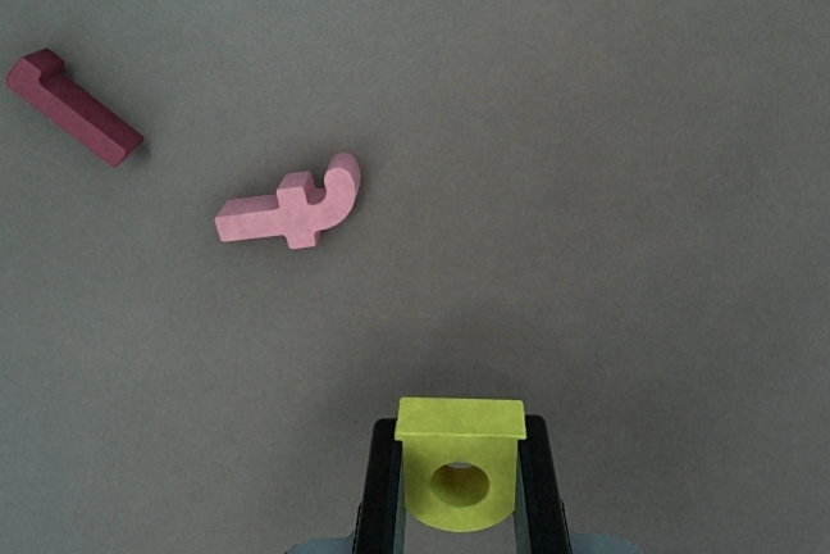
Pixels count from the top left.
Gripper-to-red thin letter at (103, 137) alignment offset, please.
=> 8.1 cm to the left and 5.6 cm up, then it's aligned.
Along the gripper's pointing direction, would the red thin letter at (103, 137) lie beyond a 2 cm advance? True or false?
=> True
